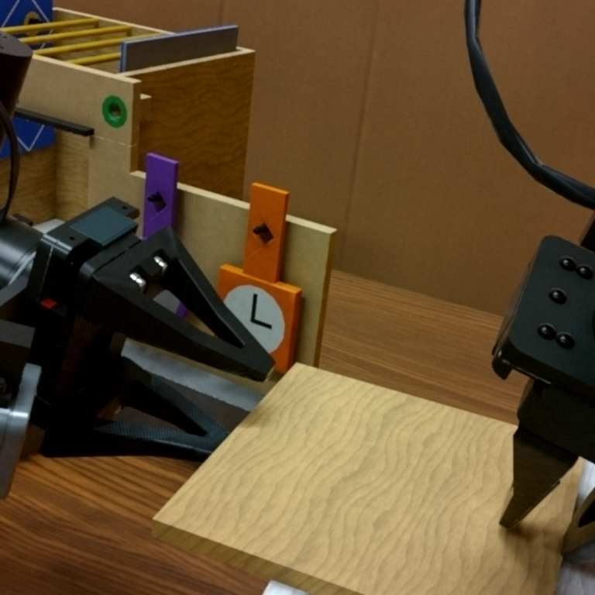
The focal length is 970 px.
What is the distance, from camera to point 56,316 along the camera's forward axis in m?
0.40

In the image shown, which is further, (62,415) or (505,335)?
(62,415)

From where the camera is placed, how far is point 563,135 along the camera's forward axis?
79.2cm

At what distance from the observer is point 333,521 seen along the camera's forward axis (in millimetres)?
359

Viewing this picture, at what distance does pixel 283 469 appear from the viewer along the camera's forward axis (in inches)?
15.18

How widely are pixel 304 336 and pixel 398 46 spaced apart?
0.37 metres

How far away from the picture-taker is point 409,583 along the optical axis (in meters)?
0.33

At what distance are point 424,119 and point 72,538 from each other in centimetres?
48.1

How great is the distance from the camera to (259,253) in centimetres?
54.2

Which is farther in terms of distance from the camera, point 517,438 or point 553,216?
point 553,216

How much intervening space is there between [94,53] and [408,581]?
0.55 metres

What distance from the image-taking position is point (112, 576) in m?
0.51

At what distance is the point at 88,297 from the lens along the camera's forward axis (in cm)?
38.6

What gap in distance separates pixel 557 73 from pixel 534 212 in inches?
4.60

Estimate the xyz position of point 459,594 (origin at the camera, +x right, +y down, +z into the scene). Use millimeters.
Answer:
(55, 101, 329)

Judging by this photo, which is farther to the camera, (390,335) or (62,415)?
(390,335)

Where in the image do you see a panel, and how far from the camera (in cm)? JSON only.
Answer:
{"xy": [142, 56], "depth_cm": 59.3}

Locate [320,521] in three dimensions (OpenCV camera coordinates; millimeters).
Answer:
(8, 83, 358)
